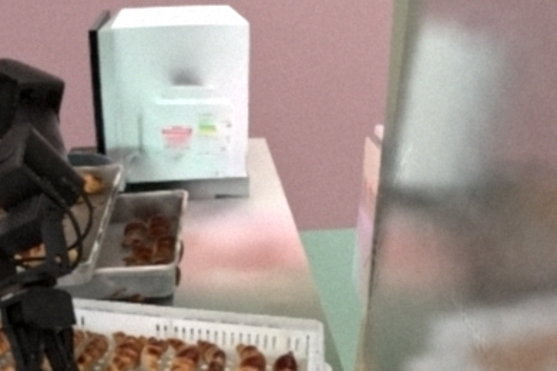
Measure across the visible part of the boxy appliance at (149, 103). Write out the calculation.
Physical span ≈ 44.1 cm
Endpoints: (92, 103), (247, 103)
Apparent span = 247 - 92 = 155 px
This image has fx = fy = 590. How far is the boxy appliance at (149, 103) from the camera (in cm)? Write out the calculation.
Distance = focal length · physical span / apparent span = 590 · 44.1 / 155 = 167.9 cm
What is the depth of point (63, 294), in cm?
71.2
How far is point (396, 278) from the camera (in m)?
0.762
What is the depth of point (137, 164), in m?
1.720
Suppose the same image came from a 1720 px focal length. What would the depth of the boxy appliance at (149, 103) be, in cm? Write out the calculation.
Distance = focal length · physical span / apparent span = 1720 · 44.1 / 155 = 489.4 cm
